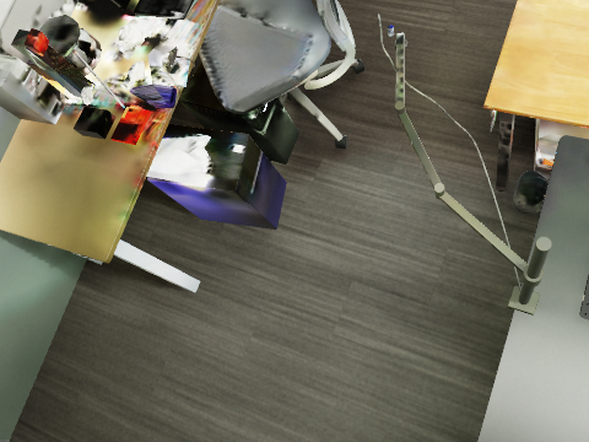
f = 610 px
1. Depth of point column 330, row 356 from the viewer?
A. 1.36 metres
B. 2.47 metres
B
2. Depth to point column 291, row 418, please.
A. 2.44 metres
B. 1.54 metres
A
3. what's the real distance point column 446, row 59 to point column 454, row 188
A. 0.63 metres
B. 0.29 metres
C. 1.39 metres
A
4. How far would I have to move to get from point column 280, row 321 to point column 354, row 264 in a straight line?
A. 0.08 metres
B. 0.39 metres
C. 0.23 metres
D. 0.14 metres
B
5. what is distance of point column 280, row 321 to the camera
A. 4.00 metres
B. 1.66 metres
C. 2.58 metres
C
